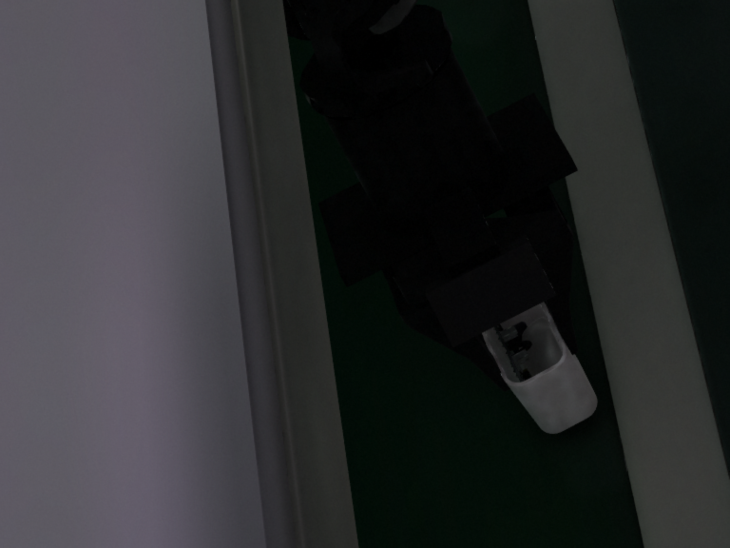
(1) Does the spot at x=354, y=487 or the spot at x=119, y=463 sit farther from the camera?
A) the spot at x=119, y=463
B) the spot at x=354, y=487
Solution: B
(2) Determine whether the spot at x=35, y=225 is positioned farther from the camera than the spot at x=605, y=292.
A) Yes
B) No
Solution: B
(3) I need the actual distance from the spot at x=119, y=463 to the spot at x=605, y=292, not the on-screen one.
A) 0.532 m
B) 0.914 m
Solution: A
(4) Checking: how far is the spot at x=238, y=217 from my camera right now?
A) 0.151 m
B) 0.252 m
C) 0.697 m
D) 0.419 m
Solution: D
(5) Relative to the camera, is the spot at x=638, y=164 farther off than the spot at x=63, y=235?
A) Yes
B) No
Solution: A
